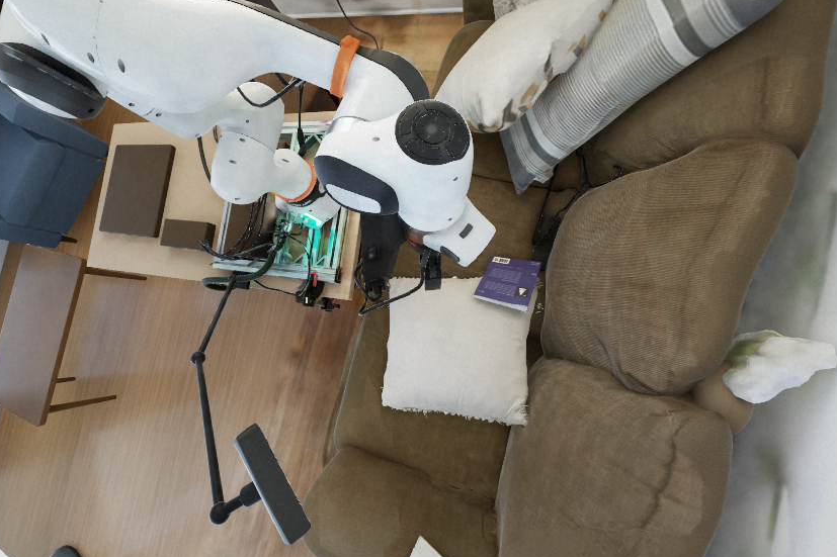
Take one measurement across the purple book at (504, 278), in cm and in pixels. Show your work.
True span ≈ 15.2 cm
Edges: (484, 272), (534, 287)
Span in pixels = √((534 − 484)² + (287 − 272)²) = 52 px
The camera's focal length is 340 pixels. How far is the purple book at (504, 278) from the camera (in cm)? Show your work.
Depth = focal length × true span ÷ span in pixels = 340 × 15.2 ÷ 52 = 99.4 cm
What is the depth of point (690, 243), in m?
0.677
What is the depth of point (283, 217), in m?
1.072
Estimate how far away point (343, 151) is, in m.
0.356
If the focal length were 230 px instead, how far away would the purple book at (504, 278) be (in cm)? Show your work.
Depth = focal length × true span ÷ span in pixels = 230 × 15.2 ÷ 52 = 67.2 cm
